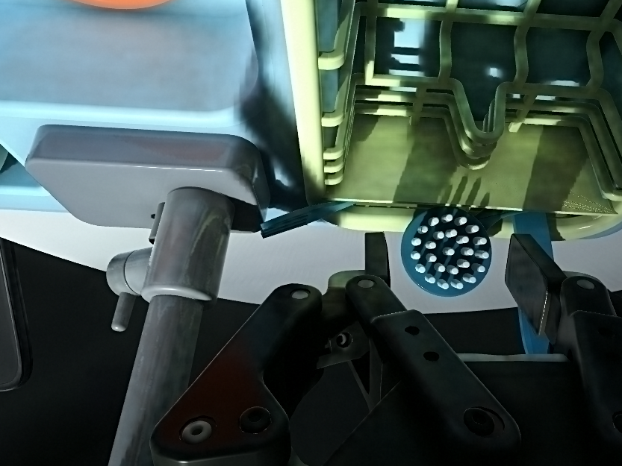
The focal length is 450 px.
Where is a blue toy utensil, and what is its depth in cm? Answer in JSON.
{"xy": [446, 253], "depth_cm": 18.4}
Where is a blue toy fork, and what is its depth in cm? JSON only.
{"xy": [313, 212], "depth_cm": 18.5}
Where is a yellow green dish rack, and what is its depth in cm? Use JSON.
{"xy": [381, 174], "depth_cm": 19.6}
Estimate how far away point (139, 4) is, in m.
0.171
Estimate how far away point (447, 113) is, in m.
0.201
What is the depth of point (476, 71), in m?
0.211
